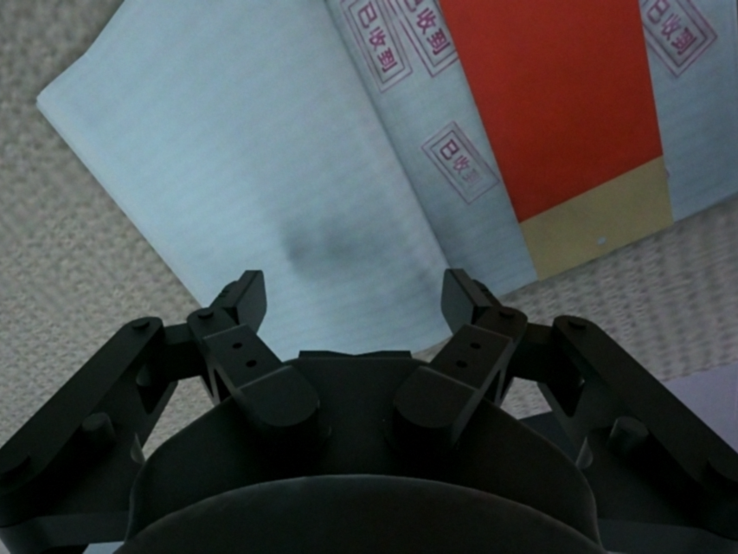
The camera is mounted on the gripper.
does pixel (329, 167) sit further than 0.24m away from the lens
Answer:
No
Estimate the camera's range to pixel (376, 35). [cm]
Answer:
About 14.5cm
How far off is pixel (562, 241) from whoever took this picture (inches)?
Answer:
About 7.4in
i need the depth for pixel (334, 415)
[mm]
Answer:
About 71mm
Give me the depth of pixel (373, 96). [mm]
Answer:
About 155mm
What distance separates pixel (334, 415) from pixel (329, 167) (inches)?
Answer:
About 4.4in
